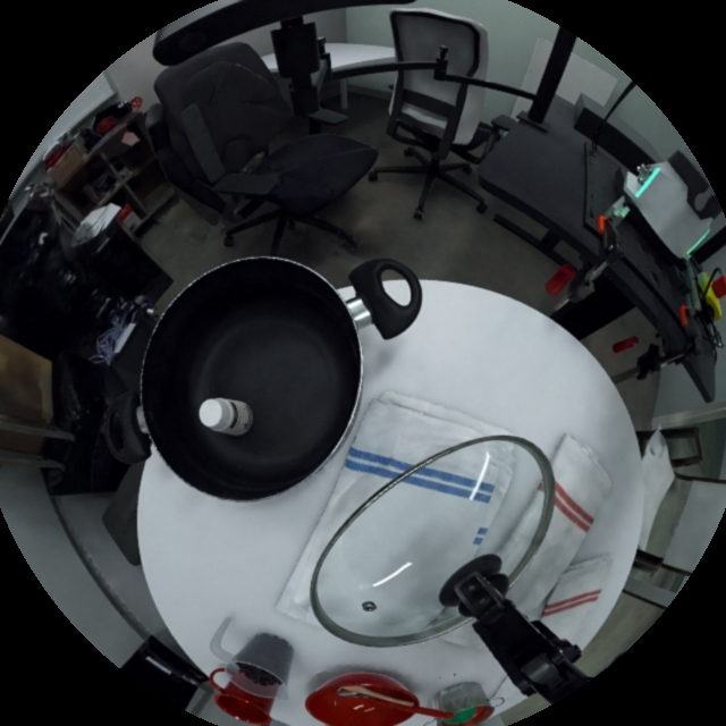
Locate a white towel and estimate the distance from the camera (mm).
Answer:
(576, 575), 229 mm

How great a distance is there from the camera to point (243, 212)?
0.91 metres

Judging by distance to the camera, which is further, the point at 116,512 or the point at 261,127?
the point at 261,127

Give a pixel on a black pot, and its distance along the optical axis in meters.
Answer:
[272,335], 0.340 meters

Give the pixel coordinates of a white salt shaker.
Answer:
(241, 423)

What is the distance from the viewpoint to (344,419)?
0.30 metres

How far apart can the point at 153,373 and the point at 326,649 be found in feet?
1.43

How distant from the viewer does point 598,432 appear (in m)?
0.30

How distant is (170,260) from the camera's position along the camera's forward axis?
1.23 metres

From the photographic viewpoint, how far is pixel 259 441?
0.991 ft

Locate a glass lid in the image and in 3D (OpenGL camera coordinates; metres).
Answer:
(480, 525), at (0.081, -0.112, -0.150)

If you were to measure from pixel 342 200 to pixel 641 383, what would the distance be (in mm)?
2126

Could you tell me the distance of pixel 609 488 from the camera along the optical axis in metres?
0.27

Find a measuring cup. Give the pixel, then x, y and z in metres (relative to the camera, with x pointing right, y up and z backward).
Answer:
(258, 649), at (-0.133, -0.363, -0.181)

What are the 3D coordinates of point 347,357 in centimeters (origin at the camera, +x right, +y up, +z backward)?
(-1.8, 0.6, -32.0)

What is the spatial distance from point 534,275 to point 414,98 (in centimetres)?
106.7

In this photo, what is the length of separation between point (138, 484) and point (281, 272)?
0.81m

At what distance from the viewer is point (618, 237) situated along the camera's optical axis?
0.657ft

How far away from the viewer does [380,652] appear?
220mm

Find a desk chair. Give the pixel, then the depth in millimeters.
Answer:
(196, 126), 506 millimeters

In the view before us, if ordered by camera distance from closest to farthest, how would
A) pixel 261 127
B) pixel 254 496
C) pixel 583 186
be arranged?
pixel 254 496 < pixel 583 186 < pixel 261 127

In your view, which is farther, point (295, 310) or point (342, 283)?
point (342, 283)

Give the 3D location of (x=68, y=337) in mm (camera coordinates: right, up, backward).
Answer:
(-1311, 114, -675)
